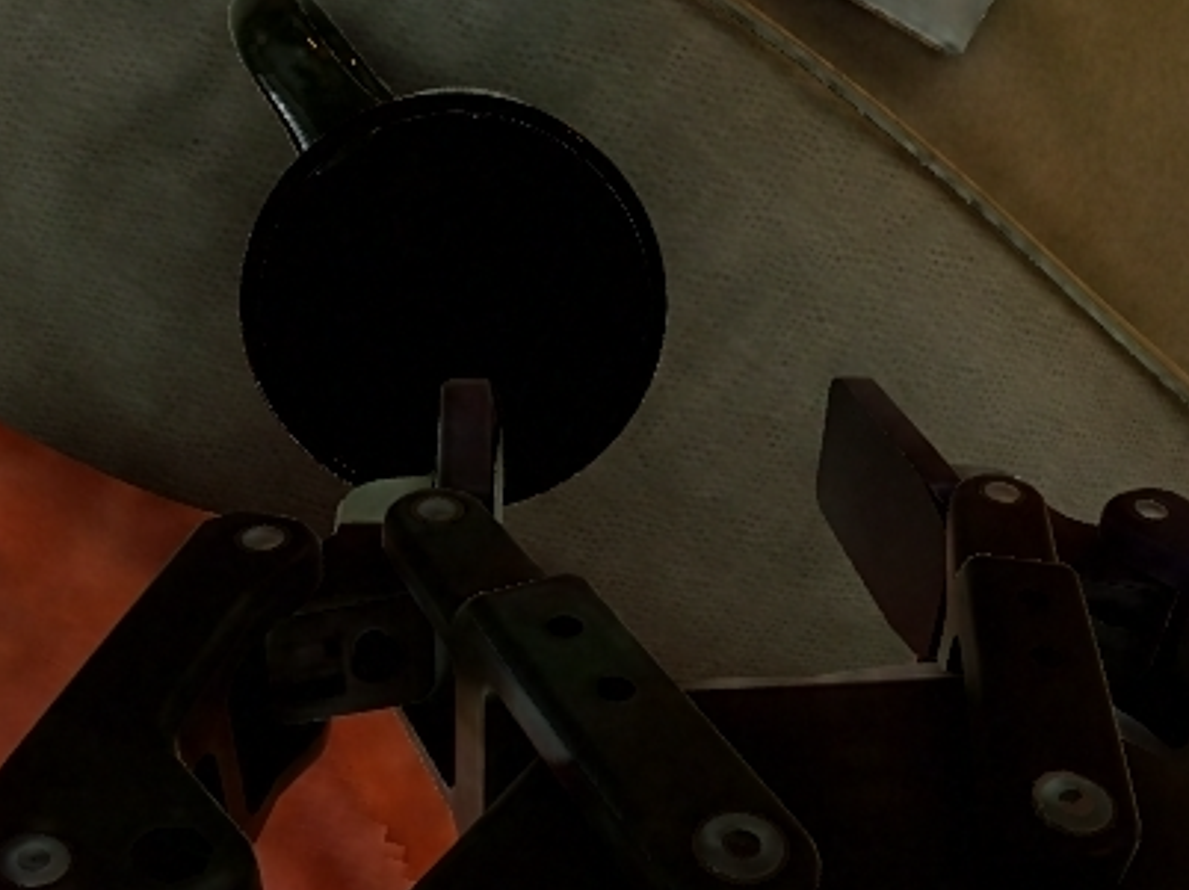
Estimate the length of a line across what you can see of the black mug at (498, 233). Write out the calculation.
Real span ~ 7.7 cm
Edges: (248, 243), (652, 227)
Span in pixels = sqrt((652 - 248)**2 + (243 - 227)**2) = 404 px
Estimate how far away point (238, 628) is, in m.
0.10
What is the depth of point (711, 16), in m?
0.30
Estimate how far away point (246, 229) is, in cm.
31.0
